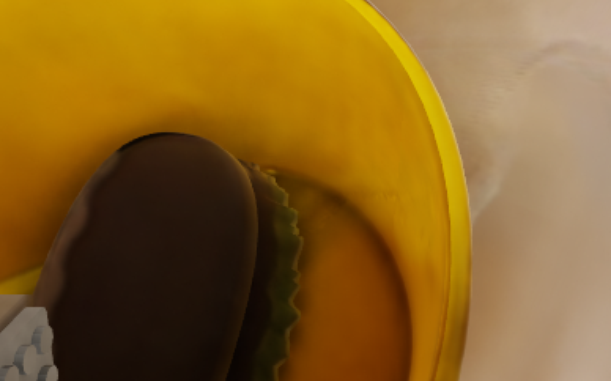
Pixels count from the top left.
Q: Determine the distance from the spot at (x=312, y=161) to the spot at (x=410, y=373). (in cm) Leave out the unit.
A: 7.6
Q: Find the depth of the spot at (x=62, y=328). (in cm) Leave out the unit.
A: 23.1
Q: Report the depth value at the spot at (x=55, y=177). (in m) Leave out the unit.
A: 0.244
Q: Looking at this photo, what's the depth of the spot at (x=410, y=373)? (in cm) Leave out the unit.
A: 23.2
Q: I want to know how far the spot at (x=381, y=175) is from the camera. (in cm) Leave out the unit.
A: 21.0
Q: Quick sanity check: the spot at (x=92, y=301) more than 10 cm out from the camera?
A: yes
